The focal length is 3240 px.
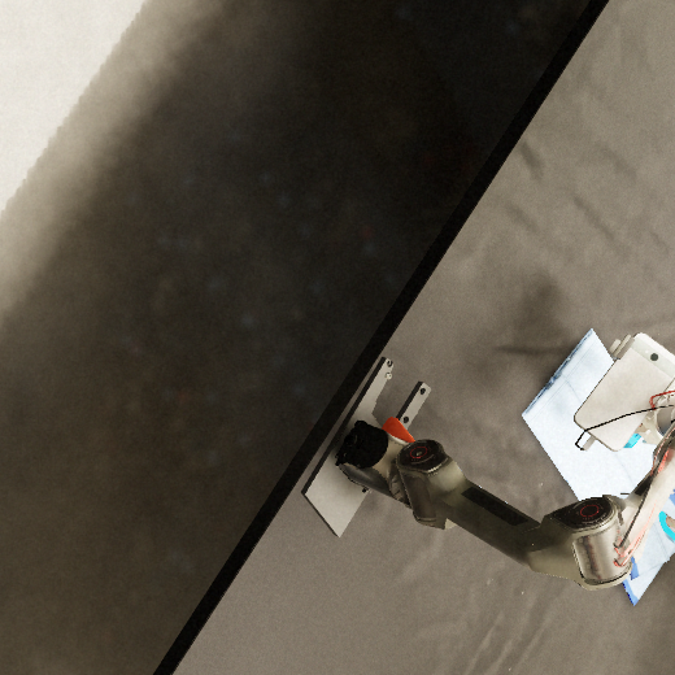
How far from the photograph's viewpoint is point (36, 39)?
4562mm

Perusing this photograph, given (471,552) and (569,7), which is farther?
(569,7)

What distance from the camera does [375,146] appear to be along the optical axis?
5040 millimetres

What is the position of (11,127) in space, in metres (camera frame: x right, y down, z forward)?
(-0.459, -0.295, 4.571)

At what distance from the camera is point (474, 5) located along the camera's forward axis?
16.744 feet

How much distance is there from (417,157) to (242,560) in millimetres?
1192

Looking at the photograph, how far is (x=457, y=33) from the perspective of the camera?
509.4cm

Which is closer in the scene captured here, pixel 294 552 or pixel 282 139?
pixel 294 552

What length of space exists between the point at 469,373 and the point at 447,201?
95.1cm

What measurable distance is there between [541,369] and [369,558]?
36.2 centimetres

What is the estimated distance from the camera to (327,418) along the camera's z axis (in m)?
4.133

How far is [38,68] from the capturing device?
4.576m

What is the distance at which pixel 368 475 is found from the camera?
13.380 feet

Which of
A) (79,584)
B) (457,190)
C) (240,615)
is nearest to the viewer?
(240,615)

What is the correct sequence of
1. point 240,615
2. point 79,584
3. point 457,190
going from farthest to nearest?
point 457,190 → point 79,584 → point 240,615

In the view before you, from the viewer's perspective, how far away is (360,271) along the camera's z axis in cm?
508.5

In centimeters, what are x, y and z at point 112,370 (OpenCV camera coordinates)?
(-33.3, 4.9, 480.3)

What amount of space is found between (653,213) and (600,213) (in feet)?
0.345

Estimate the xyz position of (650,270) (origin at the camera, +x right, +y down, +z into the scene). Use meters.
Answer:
(0.430, -0.092, 4.443)

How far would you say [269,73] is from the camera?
15.943ft

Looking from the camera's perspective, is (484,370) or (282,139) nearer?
(484,370)

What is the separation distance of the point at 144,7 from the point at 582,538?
1239mm

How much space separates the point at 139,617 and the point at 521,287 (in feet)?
3.287
